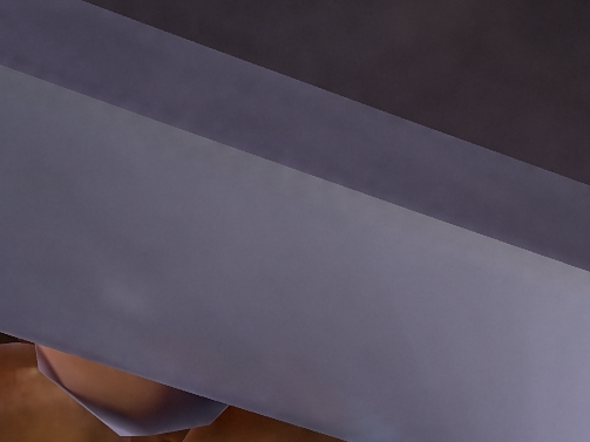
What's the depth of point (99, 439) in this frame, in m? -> The camera is 0.123 m from point (99, 439).
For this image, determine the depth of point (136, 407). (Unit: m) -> The camera is 0.099 m from point (136, 407).
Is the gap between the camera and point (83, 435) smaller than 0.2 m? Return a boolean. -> true
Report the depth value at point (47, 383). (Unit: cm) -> Point (47, 383) sits about 12.2 cm away.
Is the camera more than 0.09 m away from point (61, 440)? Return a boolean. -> true
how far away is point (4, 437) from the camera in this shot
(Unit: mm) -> I'd estimate 115 mm.
